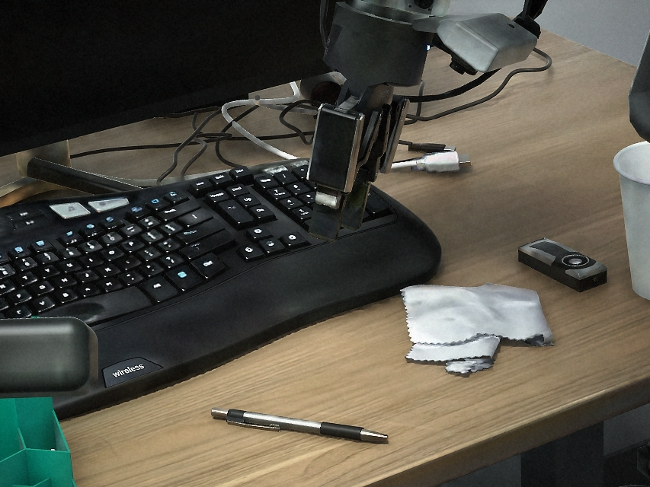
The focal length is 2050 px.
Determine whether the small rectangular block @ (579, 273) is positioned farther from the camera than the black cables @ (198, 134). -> No.
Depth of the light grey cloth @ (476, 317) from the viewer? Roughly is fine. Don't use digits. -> One hundred fifty-six centimetres.
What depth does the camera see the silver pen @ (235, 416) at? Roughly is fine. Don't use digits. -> One hundred forty-five centimetres.
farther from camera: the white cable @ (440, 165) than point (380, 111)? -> Yes.
